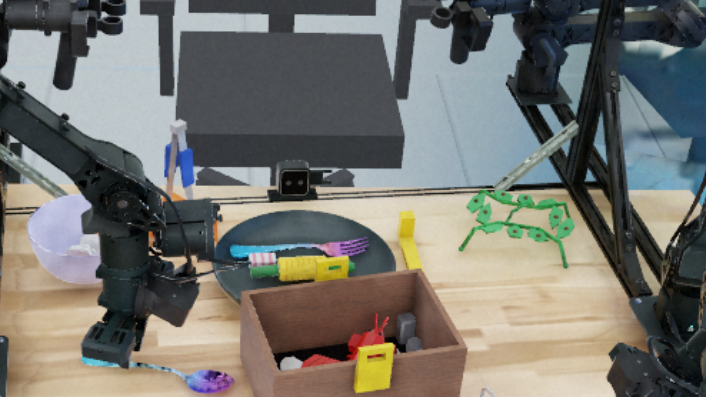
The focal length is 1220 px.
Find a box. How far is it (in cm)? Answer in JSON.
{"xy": [418, 330], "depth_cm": 155.3}
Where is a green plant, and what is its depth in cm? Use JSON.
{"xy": [543, 204], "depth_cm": 177.8}
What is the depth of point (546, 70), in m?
2.005
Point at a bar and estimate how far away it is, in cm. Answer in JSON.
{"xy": [408, 233], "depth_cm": 175.0}
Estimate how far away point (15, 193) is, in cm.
182.7
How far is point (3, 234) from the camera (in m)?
1.731
